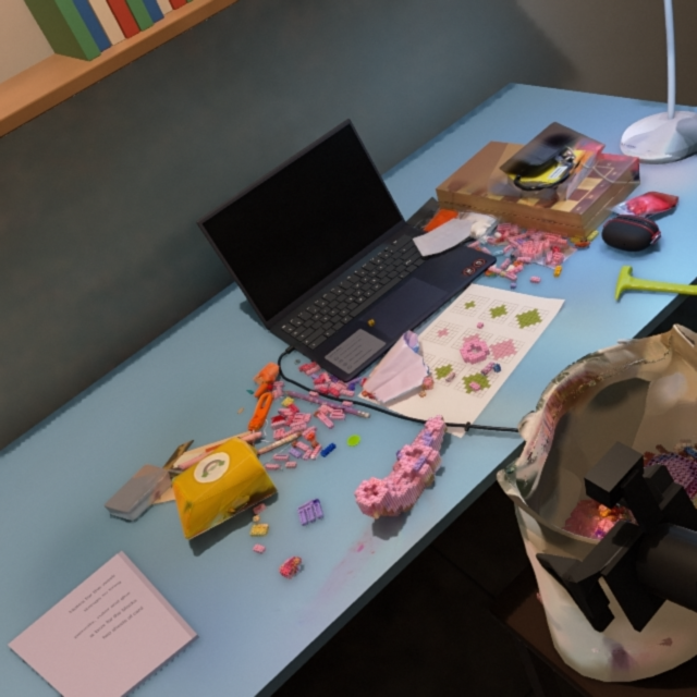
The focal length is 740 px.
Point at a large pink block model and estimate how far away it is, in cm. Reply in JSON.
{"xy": [410, 484], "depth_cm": 90.0}
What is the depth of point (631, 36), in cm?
190.6
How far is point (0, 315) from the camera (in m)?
1.225
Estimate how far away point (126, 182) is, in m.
1.269
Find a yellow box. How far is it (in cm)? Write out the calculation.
Position in the image: (239, 471)
Opposite edges: (177, 507), (260, 462)
Span in the image = √((260 - 177)² + (507 - 462)²) = 94 px
True span ≈ 12.1 cm
Depth = focal length · true span / span in the image = 740 · 12.1 / 94 = 95.3 cm
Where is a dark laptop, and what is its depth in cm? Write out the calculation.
Position in the image: (316, 290)
Opposite edges: (257, 314), (395, 201)
Span in the image = √((395 - 257)² + (314 - 201)²) = 178 px
True span ≈ 33.3 cm
Depth = focal length · true span / span in the image = 740 · 33.3 / 178 = 138.4 cm
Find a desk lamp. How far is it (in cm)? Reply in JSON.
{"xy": [670, 146], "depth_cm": 124.9}
